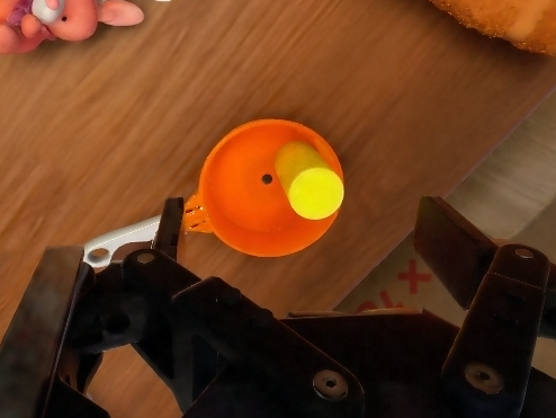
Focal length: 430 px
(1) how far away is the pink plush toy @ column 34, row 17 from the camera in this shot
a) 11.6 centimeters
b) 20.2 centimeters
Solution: b
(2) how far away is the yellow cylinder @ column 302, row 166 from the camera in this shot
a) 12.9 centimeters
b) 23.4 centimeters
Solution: b
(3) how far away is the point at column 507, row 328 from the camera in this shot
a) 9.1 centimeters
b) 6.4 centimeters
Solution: a
